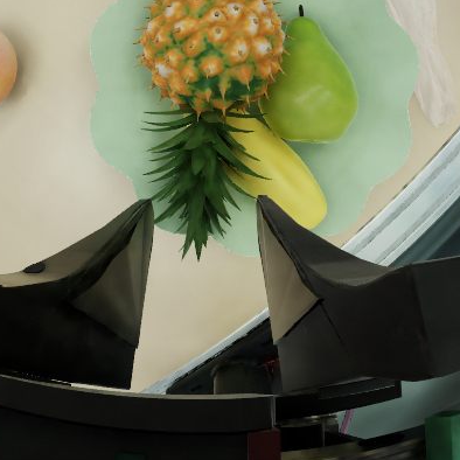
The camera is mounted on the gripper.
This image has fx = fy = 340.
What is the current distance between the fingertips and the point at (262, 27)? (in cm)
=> It measures 10.2 cm.
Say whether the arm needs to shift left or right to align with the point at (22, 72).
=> I'm going with left.
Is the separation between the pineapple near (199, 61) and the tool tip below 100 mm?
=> Yes.
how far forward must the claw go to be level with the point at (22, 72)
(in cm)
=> Looks like 16.0 cm.
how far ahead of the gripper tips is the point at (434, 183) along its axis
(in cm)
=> Around 8.8 cm forward.
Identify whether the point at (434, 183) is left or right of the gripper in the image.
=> Right, as far as I can tell.
